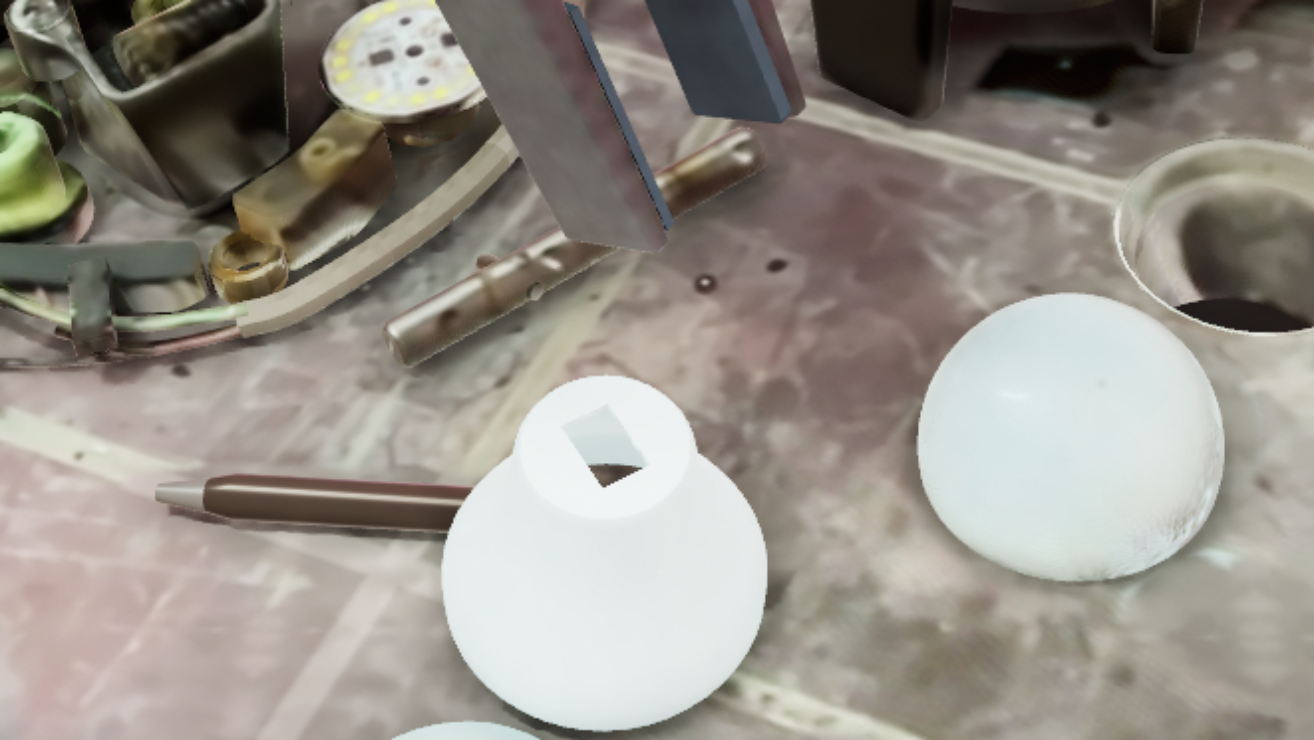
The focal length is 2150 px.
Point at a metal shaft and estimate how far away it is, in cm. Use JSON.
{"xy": [509, 273], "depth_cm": 44.1}
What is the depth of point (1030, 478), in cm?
38.2
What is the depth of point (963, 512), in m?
0.393
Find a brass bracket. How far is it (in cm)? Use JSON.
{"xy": [360, 178], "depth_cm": 46.0}
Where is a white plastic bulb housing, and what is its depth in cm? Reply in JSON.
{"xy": [533, 577], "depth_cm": 35.9}
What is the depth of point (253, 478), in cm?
40.8
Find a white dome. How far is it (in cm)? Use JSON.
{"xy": [1106, 406], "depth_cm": 38.1}
